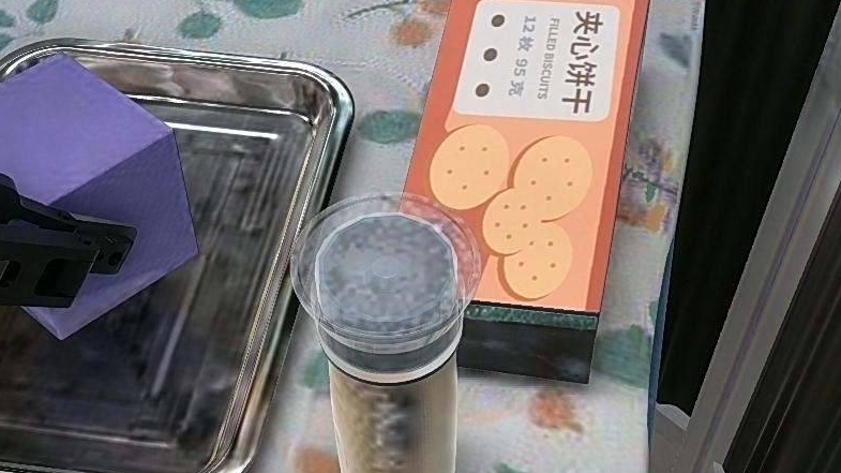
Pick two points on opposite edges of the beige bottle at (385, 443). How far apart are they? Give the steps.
Actual size ≈ 4.2 cm
Endpoints: (337, 447), (456, 439)
Size in pixels = sqrt((456 - 337)^2 + (447 - 439)^2) = 119 px
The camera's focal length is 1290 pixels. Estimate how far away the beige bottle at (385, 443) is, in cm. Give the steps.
Depth = focal length * actual size / size in pixels = 1290 * 4.2 / 119 = 45.5 cm
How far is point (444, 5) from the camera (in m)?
0.695
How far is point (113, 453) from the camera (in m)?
0.527
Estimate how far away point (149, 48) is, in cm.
64.4
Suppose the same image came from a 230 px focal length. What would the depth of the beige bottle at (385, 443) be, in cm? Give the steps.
Depth = focal length * actual size / size in pixels = 230 * 4.2 / 119 = 8.1 cm
